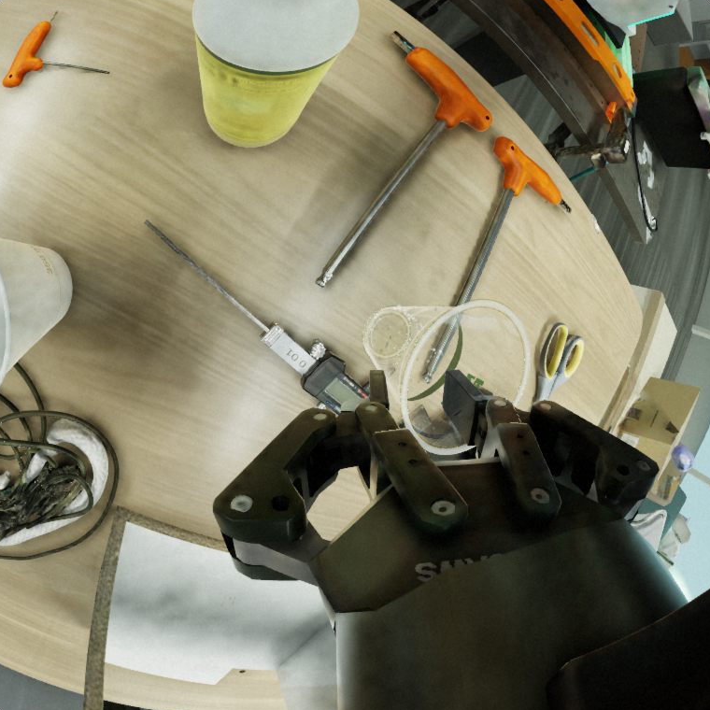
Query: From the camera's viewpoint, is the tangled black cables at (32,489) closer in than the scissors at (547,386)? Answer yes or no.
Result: Yes.
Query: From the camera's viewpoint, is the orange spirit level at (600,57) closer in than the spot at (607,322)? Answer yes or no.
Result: Yes.
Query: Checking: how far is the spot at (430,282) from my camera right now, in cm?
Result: About 28.8 cm.
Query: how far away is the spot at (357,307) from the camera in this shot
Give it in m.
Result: About 0.272 m.
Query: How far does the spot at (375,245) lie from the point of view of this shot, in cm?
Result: About 26.1 cm.
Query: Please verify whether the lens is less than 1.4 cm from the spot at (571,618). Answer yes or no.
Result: No.
